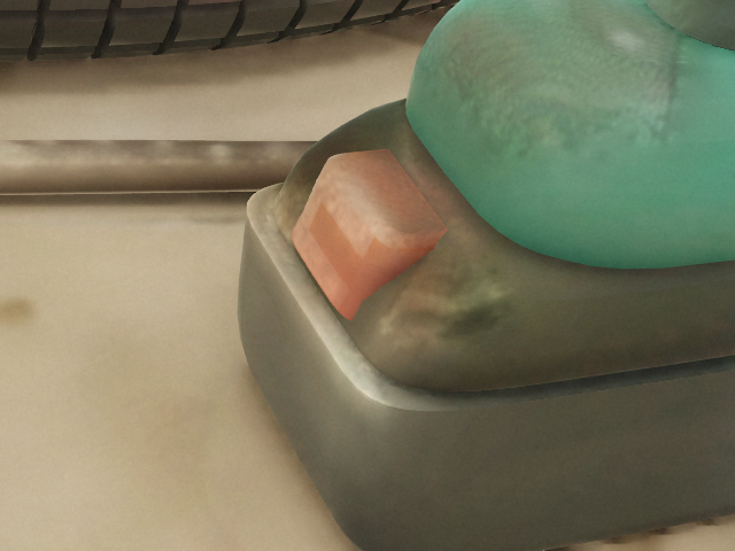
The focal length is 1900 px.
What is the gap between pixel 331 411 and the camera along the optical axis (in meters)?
0.325

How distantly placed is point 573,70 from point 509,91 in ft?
0.038

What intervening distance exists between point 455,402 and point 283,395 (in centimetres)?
4.3

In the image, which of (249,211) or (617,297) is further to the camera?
(249,211)

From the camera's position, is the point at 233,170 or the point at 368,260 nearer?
the point at 368,260

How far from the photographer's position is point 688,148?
12.17 inches

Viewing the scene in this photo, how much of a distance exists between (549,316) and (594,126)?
0.104 ft

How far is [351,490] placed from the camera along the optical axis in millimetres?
326

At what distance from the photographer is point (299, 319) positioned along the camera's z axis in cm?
33.3

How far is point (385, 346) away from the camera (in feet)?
1.034

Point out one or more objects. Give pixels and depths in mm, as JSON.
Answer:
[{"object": "metal rod", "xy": [60, 170], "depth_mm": 412}]

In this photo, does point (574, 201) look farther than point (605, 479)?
No

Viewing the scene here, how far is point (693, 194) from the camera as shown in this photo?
311mm

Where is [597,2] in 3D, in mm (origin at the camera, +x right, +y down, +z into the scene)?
(40, -47, 328)

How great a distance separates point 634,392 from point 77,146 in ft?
0.483

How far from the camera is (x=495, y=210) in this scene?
1.041ft

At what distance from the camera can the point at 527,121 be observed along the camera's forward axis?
31.2 centimetres

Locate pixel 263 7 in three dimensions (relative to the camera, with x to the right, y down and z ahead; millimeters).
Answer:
(-25, -64, 456)
